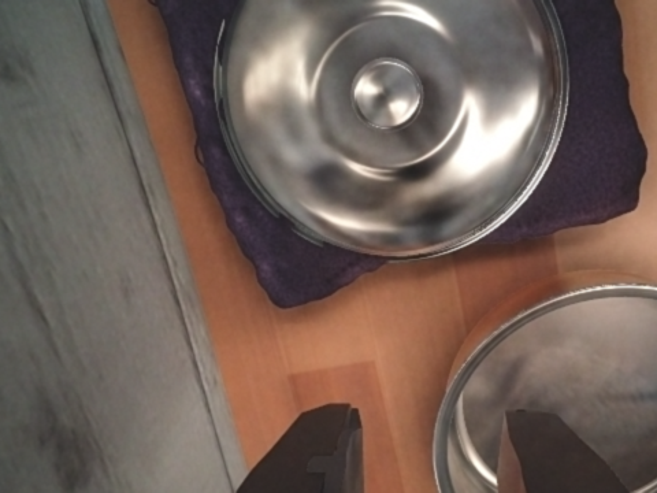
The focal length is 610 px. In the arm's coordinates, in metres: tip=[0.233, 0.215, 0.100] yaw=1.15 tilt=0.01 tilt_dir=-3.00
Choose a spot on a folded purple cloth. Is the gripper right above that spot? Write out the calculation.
Folded purple cloth: pixel (581, 163)
Spot straight below the gripper: (428, 346)
Gap right in the picture ≈ 0.041 m
Gap up in the picture ≈ 0.058 m
Picture right, in the arm's axes = (cos(yaw), sin(yaw)) = (cos(1.15), sin(1.15)) = (0.408, 0.913)
Picture up, in the arm's axes = (-sin(yaw), cos(yaw)) = (-0.913, 0.408)
Move = gap right × picture right + gap up × picture up = 0.041 × (0.408, 0.913) + 0.058 × (-0.913, 0.408) = (-0.036, 0.061) m
New position = tip + move = (0.233, 0.215) + (-0.036, 0.061) = (0.197, 0.276) m
Length of the move = √((-0.036)² + 0.061²) = 0.071 m
Lined up (within 0.02 m)? 0.071 ≥ 0.02, so no
